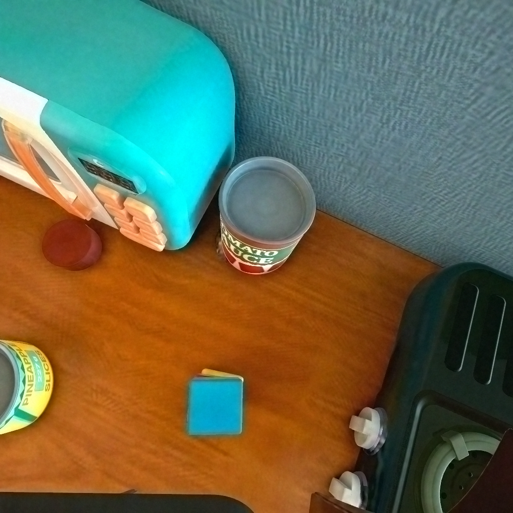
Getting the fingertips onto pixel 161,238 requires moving 5.0 cm left, 7.0 cm up and 14.7 cm forward.
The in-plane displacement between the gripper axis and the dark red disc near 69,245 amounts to 13.2 cm left and 5.7 cm up.
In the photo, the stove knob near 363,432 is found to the right of the gripper.
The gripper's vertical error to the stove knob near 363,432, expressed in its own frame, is 6.7 cm down.
